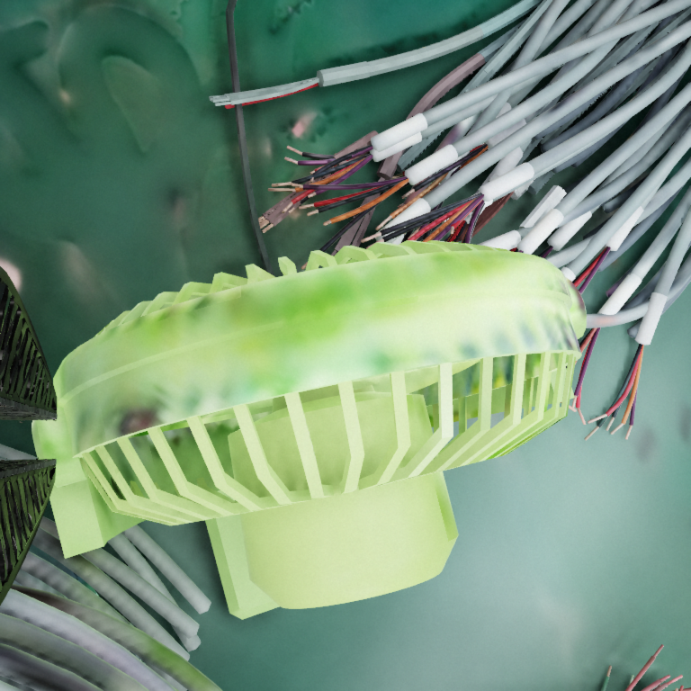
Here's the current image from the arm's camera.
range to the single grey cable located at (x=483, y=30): 0.375 meters.
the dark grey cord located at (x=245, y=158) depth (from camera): 0.337 meters.
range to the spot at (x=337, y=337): 0.164 meters.
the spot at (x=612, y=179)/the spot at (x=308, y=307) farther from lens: The spot at (x=612, y=179).
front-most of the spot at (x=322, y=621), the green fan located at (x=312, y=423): The green fan located at (x=312, y=423).
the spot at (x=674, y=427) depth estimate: 0.384 meters.
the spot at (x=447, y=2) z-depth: 0.381 meters.
